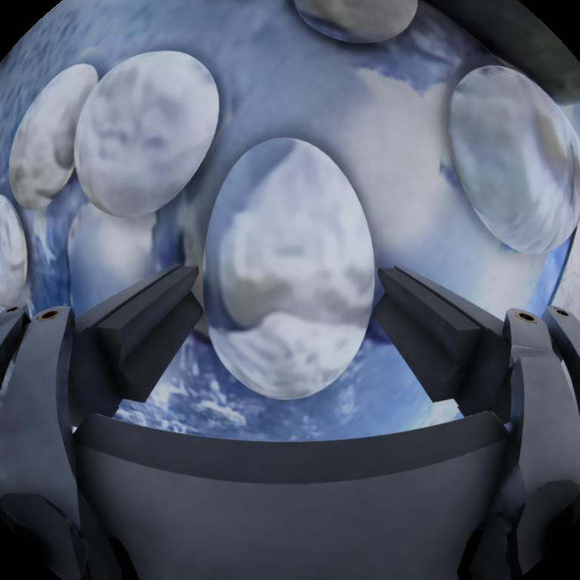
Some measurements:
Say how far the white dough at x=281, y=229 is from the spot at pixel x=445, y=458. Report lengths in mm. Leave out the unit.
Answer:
83
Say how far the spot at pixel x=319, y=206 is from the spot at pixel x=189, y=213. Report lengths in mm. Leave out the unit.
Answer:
60
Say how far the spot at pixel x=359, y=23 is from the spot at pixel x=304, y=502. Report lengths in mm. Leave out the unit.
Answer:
147
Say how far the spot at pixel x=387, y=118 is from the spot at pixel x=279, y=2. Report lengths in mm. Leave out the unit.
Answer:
87
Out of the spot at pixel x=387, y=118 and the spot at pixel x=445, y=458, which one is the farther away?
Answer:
spot at pixel x=387, y=118
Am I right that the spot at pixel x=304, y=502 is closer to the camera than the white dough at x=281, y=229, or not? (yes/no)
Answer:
yes
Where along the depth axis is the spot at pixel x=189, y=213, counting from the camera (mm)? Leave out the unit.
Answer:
107
